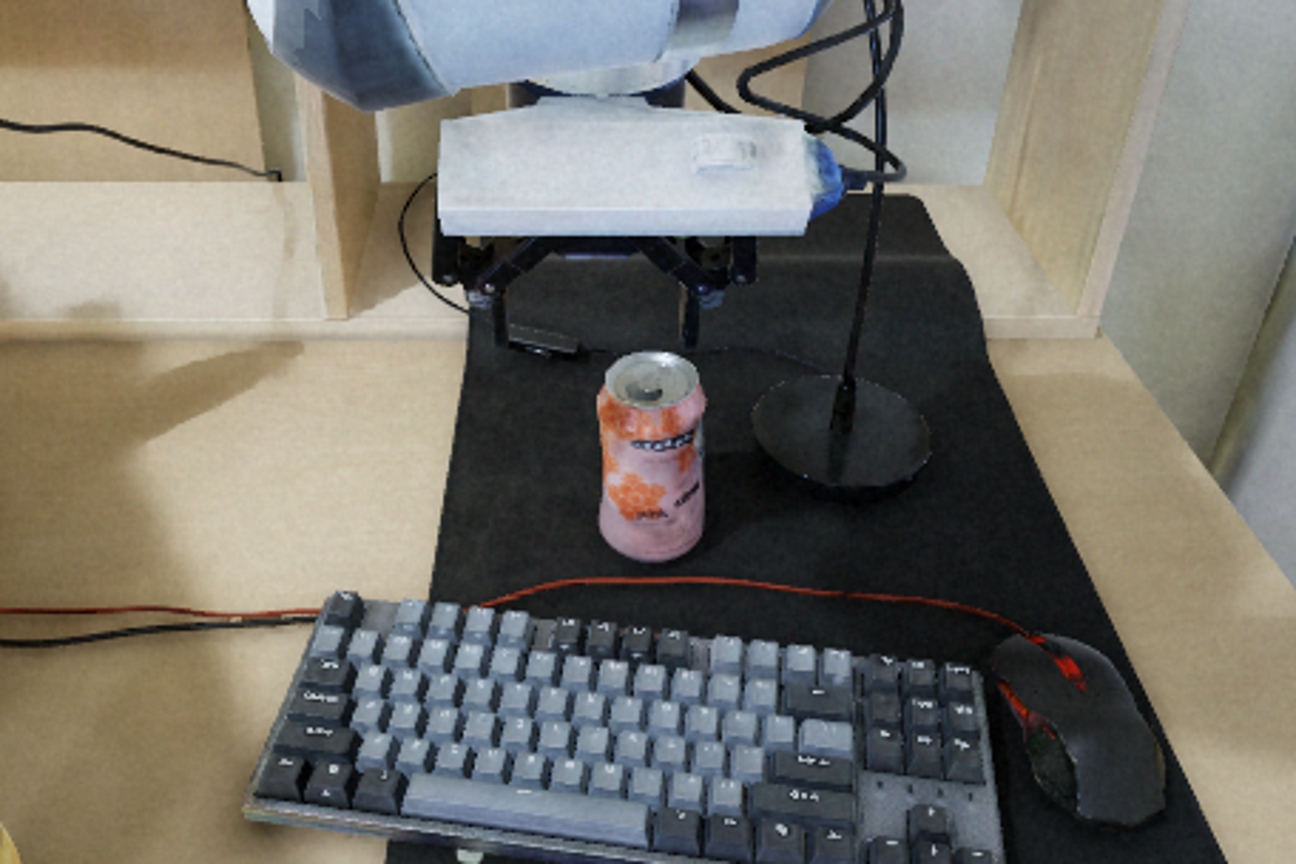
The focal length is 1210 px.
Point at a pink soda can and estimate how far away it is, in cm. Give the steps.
Location: (669, 399)
Endpoints: (650, 352), (650, 562)
Size in the image = 562 − 352 = 210 px
Actual size ≈ 12.7 cm
Depth = focal length × actual size / size in the image = 1210 × 12.7 / 210 = 73.2 cm
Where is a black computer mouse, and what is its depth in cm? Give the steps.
Location: (1087, 709)
Endpoints: (1045, 634), (1128, 834)
Size in the image = √((1128 − 1045)² + (834 − 634)²) = 217 px
Actual size ≈ 10.9 cm
Depth = focal length × actual size / size in the image = 1210 × 10.9 / 217 = 60.8 cm
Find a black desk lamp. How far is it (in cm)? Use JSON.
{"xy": [873, 441], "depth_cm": 81.5}
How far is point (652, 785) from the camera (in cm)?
57.5
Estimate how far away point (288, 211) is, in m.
1.081
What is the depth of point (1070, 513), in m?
0.798
